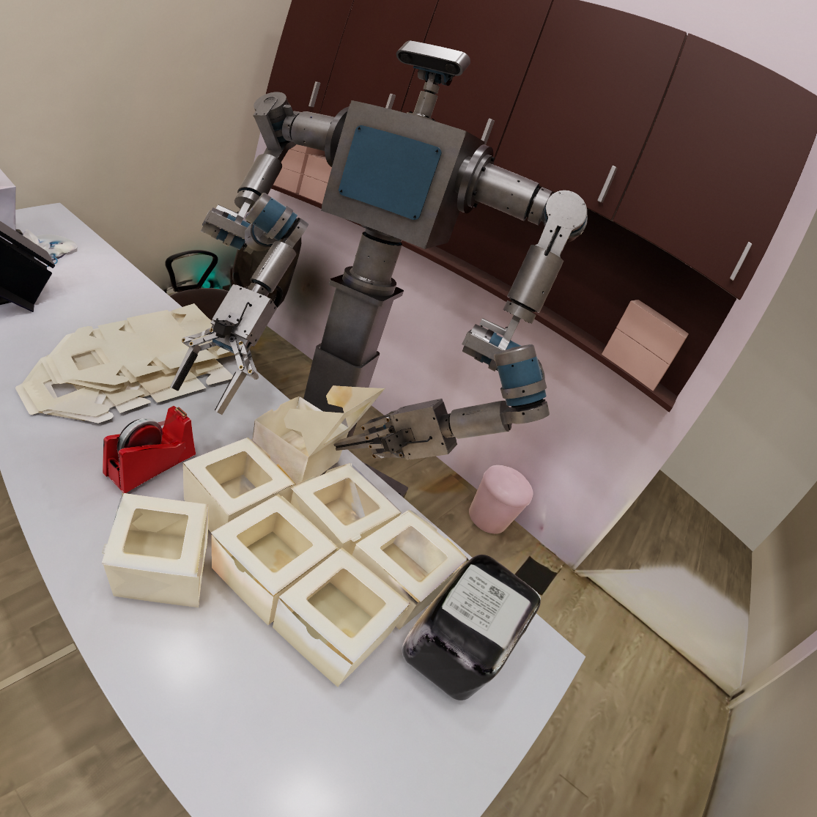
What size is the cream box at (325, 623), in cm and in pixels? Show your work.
Real size ≈ 15.3 cm
Endpoints: (299, 652), (373, 573)
Size in the image = √((373 − 299)² + (652 − 573)²) = 108 px
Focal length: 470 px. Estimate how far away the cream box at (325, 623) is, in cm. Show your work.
Distance = focal length × real size / size in the image = 470 × 15.3 / 108 = 66.6 cm
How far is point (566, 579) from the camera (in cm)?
208.2
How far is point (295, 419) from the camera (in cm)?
77.9
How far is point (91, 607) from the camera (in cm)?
57.4
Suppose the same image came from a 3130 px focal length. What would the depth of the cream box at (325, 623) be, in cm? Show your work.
Distance = focal length × real size / size in the image = 3130 × 15.3 / 108 = 443.4 cm
